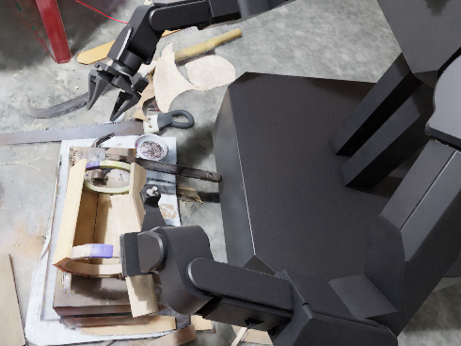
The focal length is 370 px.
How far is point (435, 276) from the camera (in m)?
0.502
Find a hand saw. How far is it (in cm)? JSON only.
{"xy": [13, 139], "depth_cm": 108.9}
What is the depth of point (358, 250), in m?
0.845
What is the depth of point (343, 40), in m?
1.650
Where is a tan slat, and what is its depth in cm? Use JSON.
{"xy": [155, 325], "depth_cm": 89.9}
